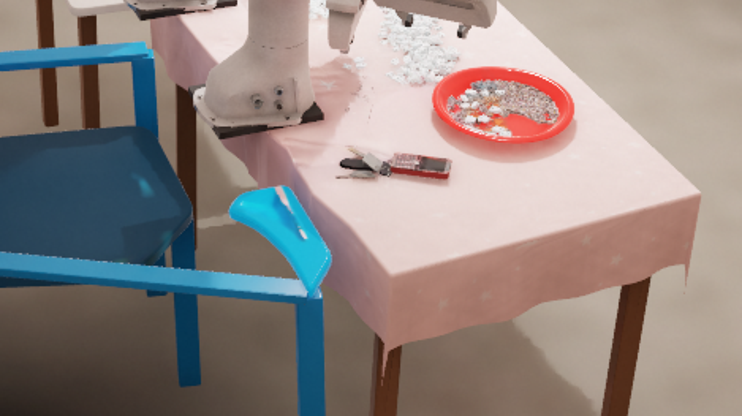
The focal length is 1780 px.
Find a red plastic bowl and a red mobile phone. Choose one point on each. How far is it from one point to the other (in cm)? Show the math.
Red plastic bowl: pixel (524, 135), depth ≈ 330.3 cm
Red mobile phone: pixel (443, 168), depth ≈ 316.4 cm
Difference across the image ≈ 15.6 cm
Depth difference = 330.3 - 316.4 = 13.9 cm
Distance = √(difference across the image² + depth difference²) = √(15.6² + 13.9²) = 20.9 cm
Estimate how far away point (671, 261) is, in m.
3.280
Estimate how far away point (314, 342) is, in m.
3.003
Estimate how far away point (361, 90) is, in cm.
338.9
